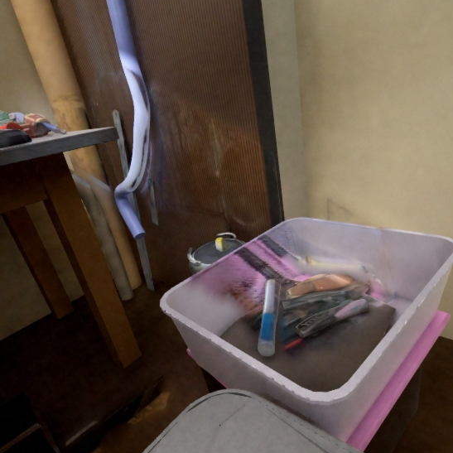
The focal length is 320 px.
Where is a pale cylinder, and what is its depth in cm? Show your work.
Pixel: (120, 269)
Opposite edges: (80, 176), (129, 298)
Apparent size = sqrt((129 - 80)**2 + (298 - 176)**2) = 131 px
Physical size ~ 34.9 cm
Distance from the camera = focal length * physical size / apparent size = 320 * 34.9 / 131 = 85.3 cm
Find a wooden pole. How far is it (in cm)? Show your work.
Pixel: (57, 57)
Opposite edges: (35, 65), (67, 53)
Apparent size = sqrt((67 - 35)**2 + (65 - 53)**2) = 34 px
Physical size ~ 7.5 cm
Distance from the camera = focal length * physical size / apparent size = 320 * 7.5 / 34 = 70.6 cm
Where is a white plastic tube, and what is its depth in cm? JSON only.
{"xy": [140, 88], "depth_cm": 63.5}
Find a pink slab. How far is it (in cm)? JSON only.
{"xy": [380, 407], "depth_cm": 34.8}
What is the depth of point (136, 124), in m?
0.66
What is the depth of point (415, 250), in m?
0.46
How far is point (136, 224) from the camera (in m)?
0.80
